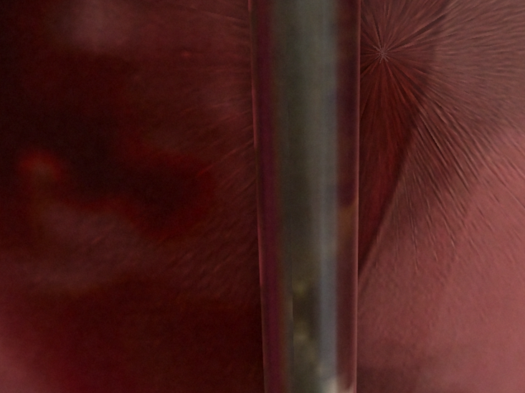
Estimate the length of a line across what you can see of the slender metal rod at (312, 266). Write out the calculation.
Physical span ≈ 1.5 cm
Edge pixels: (259, 266), (357, 266)
Span in the image = 357 - 259 = 98 px
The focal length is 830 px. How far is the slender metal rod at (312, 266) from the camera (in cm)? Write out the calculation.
Depth = focal length × physical span / span in the image = 830 × 1.5 / 98 = 12.7 cm
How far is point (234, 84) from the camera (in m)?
0.14
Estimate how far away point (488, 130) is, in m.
0.14
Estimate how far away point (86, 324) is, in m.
0.16
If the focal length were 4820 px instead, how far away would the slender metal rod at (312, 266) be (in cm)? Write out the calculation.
Depth = focal length × physical span / span in the image = 4820 × 1.5 / 98 = 73.8 cm
